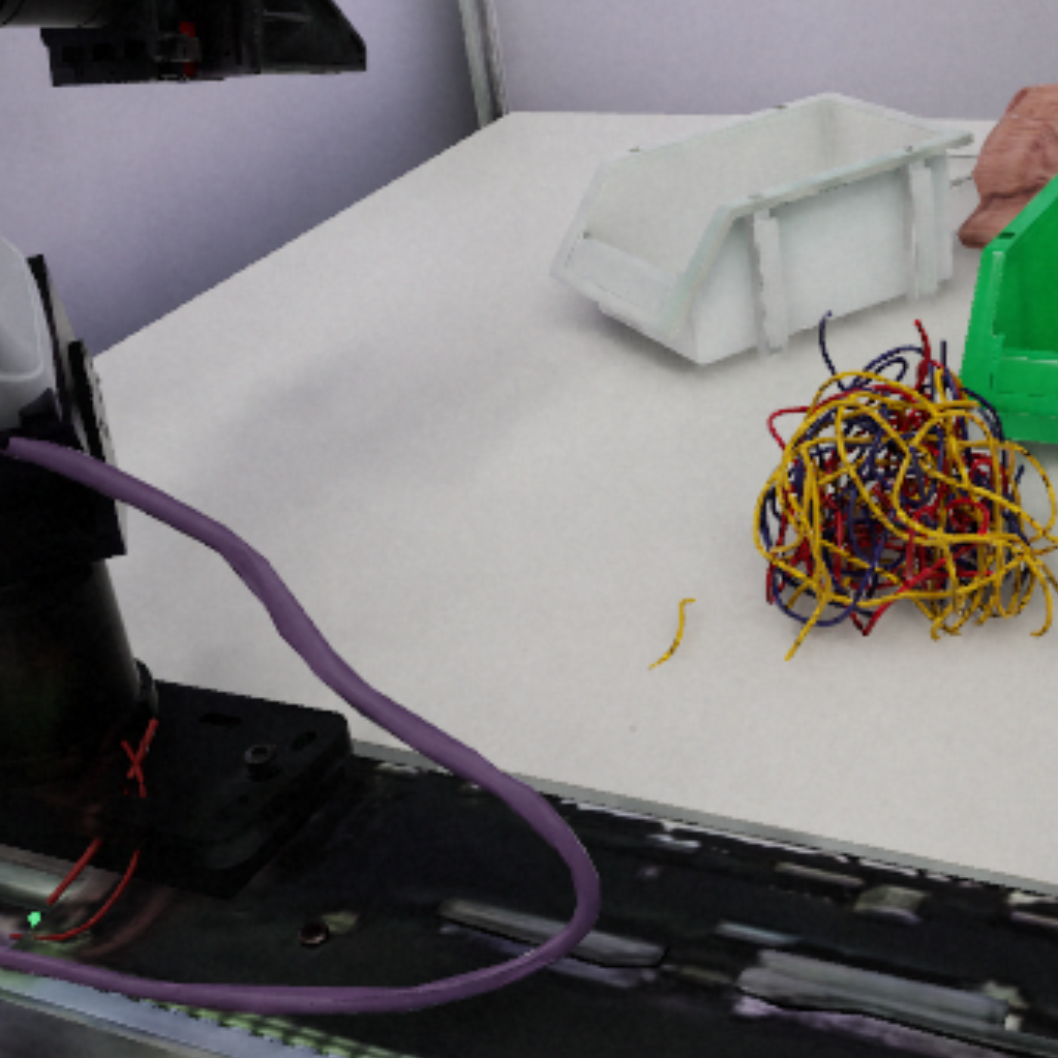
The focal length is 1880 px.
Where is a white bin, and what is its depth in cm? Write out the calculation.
Location: (681, 228)
Endpoints: (574, 289), (948, 180)
Size in the image = √((948 - 574)² + (289 - 180)²) = 390 px
Actual size ≈ 19.1 cm
Depth = focal length · actual size / size in the image = 1880 · 19.1 / 390 = 92.1 cm
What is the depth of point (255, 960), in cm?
54.2
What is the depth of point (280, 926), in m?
0.554
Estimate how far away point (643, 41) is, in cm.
132.1
